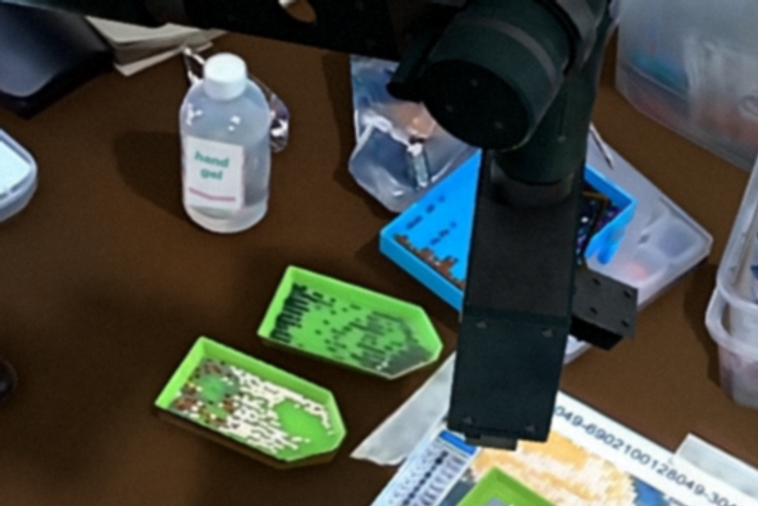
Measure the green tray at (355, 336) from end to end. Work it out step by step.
Actual size ≈ 9.0 cm
Edges: (271, 303), (438, 355)
Size in the image = sqrt((438 - 271)^2 + (355 - 303)^2) = 175 px
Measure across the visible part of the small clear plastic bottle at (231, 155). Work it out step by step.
Actual size ≈ 4.5 cm
Edges: (180, 155), (269, 155)
Size in the image = 269 - 180 = 89 px
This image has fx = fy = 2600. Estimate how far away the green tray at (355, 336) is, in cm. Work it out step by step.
Depth = focal length * actual size / size in the image = 2600 * 9.0 / 175 = 133.7 cm
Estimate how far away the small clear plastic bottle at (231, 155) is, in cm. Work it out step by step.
Depth = focal length * actual size / size in the image = 2600 * 4.5 / 89 = 131.5 cm
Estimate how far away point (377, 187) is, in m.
1.364
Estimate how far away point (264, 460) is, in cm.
128.2
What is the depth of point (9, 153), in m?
1.354
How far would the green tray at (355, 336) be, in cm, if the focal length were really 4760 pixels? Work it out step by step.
Depth = focal length * actual size / size in the image = 4760 * 9.0 / 175 = 244.8 cm
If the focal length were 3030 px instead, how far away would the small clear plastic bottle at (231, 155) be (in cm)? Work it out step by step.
Depth = focal length * actual size / size in the image = 3030 * 4.5 / 89 = 153.2 cm
